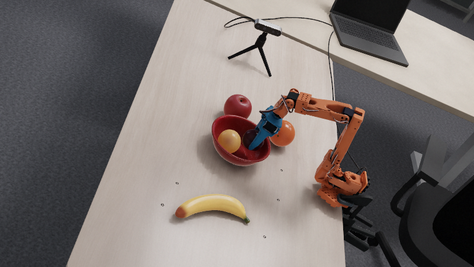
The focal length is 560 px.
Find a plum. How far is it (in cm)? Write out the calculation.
Position in the image: (250, 133)
Endpoints: (244, 145), (253, 129)
Apparent size = √((253 − 244)² + (145 − 129)²) = 18 px
Real size ≈ 4.8 cm
Distance = focal length × real size / apparent size = 560 × 4.8 / 18 = 149.3 cm
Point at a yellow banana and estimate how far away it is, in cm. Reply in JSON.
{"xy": [187, 209], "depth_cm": 122.6}
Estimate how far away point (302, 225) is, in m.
1.382
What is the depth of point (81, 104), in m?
2.448
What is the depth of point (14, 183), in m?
2.023
